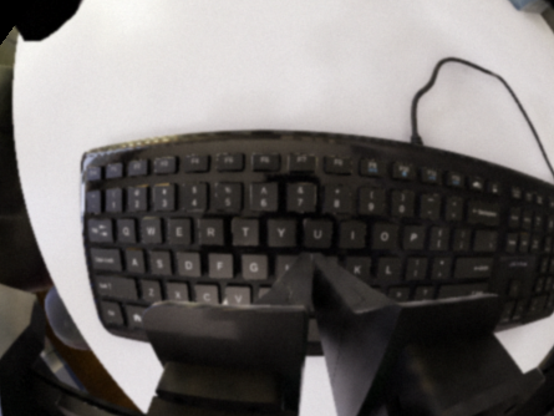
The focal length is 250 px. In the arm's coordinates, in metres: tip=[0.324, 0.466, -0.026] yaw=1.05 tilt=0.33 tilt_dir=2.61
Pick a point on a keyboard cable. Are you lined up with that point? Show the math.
Keyboard cable: at (455, 60)
Going straight down, the gripper lands at: (305, 256)
Offset right in the image ≈ 0.123 m
Offset up in the image ≈ 0.157 m
Image right, in the arm's axes = (cos(yaw), sin(yaw)) = (cos(1.05), sin(1.05)) = (0.498, 0.867)
Image up, in the arm's axes = (-sin(yaw), cos(yaw)) = (-0.867, 0.498)
Move = offset right × image right + offset up × image up = 0.123 × (0.498, 0.867) + 0.157 × (-0.867, 0.498) = (-0.075, 0.185) m
Goal = tip + move = (0.324, 0.466) + (-0.075, 0.185) = (0.249, 0.651) m
Distance to move = √((-0.075)² + 0.185²) = 0.200 m
Lined up (within 0.02 m)? 0.200 ≥ 0.02, so no
